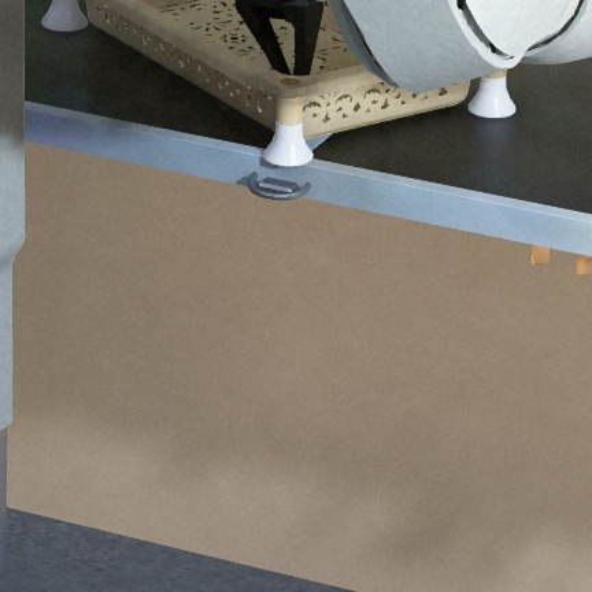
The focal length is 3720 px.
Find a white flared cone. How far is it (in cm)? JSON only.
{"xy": [296, 151], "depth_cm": 252.9}
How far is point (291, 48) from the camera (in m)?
2.719
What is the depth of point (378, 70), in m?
1.977
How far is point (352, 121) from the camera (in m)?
2.579
